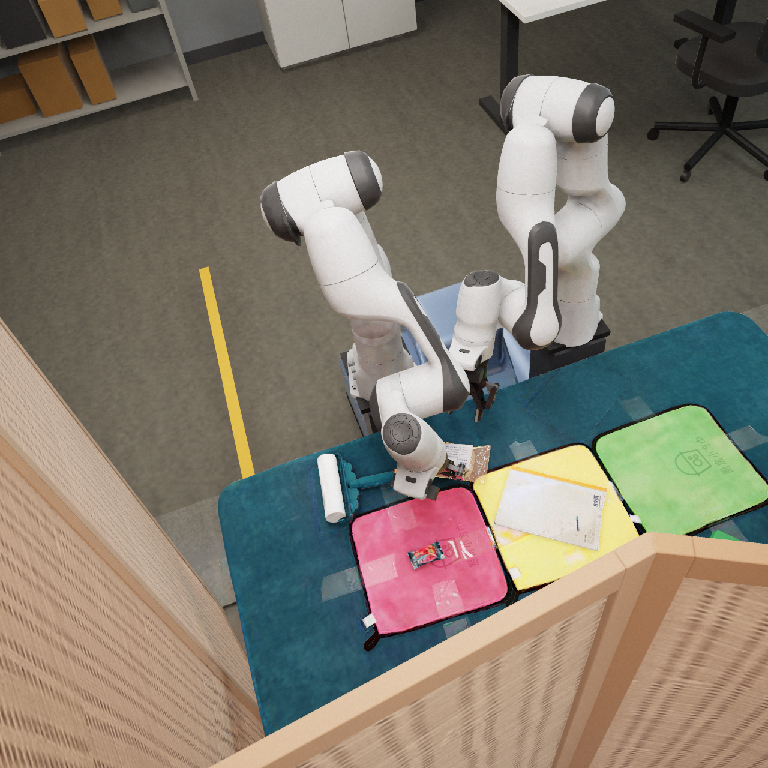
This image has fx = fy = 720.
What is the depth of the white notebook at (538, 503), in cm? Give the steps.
Physical size: about 21.2 cm
Opposite edges: (502, 495), (601, 519)
Size in pixels = sqrt((601 - 502)^2 + (519 - 495)^2) = 102 px
Depth = focal length * physical size / size in pixels = 720 * 21.2 / 102 = 149.6 cm
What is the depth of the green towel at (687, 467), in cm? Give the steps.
Physical size: about 33.9 cm
Opposite edges: (600, 461), (763, 474)
Size in pixels = sqrt((763 - 600)^2 + (474 - 461)^2) = 164 px
Depth = focal length * physical size / size in pixels = 720 * 33.9 / 164 = 148.8 cm
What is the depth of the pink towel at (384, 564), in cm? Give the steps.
Physical size: about 38.2 cm
Opposite edges: (321, 586), (491, 527)
Size in pixels = sqrt((491 - 321)^2 + (586 - 527)^2) = 180 px
Depth = focal length * physical size / size in pixels = 720 * 38.2 / 180 = 152.8 cm
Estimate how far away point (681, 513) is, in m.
1.506
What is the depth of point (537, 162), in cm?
129.1
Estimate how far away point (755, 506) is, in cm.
149.5
